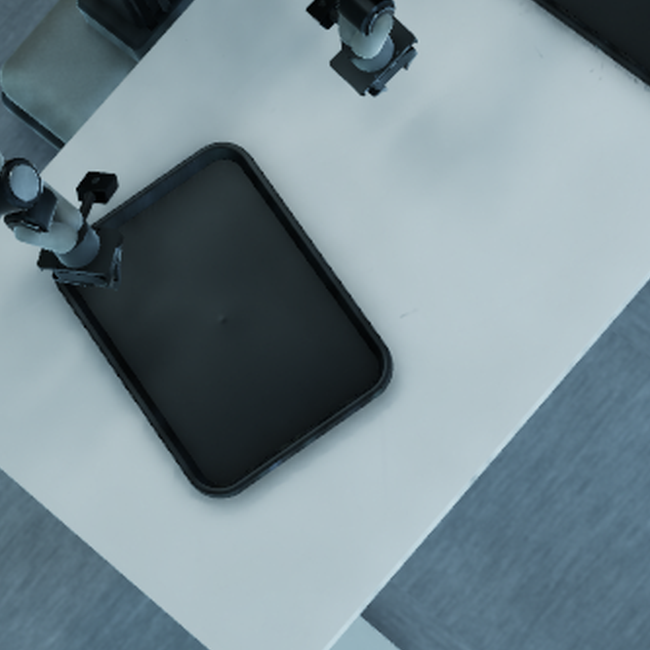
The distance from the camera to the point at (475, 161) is 4.51m.
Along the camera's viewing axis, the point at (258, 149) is 4.57m out.
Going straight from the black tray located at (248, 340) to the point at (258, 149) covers 0.27m.
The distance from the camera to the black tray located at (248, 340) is 4.49m.
